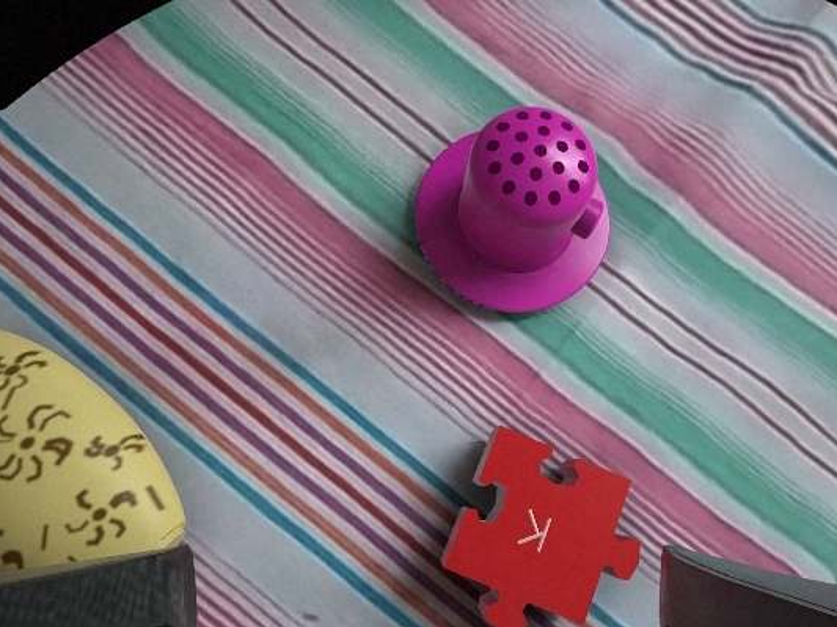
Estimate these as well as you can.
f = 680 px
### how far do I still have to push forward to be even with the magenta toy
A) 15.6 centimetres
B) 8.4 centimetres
B) 8.4 centimetres

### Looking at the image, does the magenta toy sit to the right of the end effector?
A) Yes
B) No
A) Yes

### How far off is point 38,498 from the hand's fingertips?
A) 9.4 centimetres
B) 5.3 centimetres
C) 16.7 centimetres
A) 9.4 centimetres

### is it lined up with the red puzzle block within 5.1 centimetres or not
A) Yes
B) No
A) Yes

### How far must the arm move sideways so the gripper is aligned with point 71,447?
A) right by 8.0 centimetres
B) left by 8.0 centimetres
B) left by 8.0 centimetres

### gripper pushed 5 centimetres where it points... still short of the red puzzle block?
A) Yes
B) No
A) Yes

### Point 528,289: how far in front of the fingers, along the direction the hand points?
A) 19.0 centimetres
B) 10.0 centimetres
B) 10.0 centimetres

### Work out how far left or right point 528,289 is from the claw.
Right by 2.0 centimetres.

